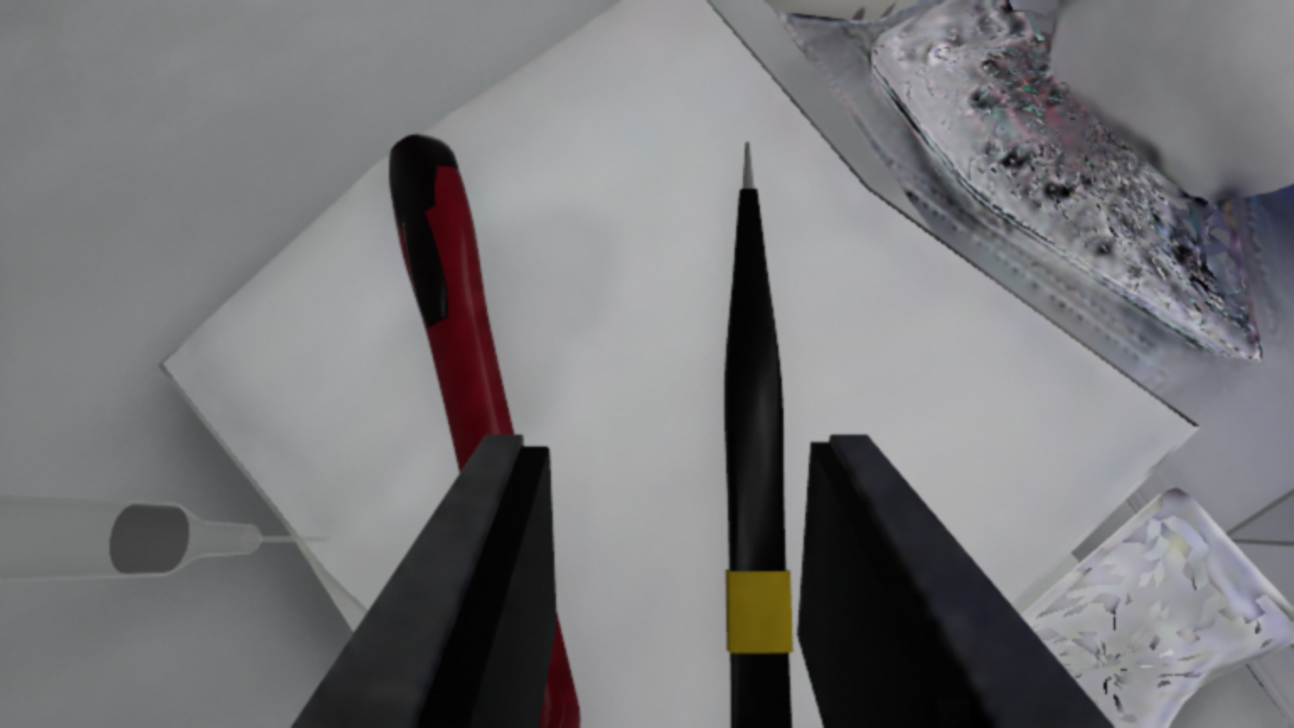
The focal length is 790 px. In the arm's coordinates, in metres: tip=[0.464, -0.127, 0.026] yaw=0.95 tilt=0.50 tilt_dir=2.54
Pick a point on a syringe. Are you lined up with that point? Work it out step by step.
Syringe: pixel (41, 551)
Spot straight below the gripper: (666, 525)
Gap right in the picture ≈ -0.085 m
Gap up in the picture ≈ -0.002 m
Picture right, in the arm's axes = (cos(yaw), sin(yaw)) = (cos(0.95), sin(0.95)) = (0.582, 0.813)
Picture up, in the arm's axes = (-sin(yaw), cos(yaw)) = (-0.813, 0.582)
Move = gap right · picture right + gap up · picture up = -0.085 · (0.582, 0.813) + (-0.002) · (-0.813, 0.582) = (-0.048, -0.070) m
Target = tip + move = (0.464, -0.127) + (-0.048, -0.070) = (0.416, -0.197) m
Distance to move = √((-0.048)² + (-0.070)²) = 0.085 m
Lined up (within 0.02 m)? 0.085 ≥ 0.02, so no
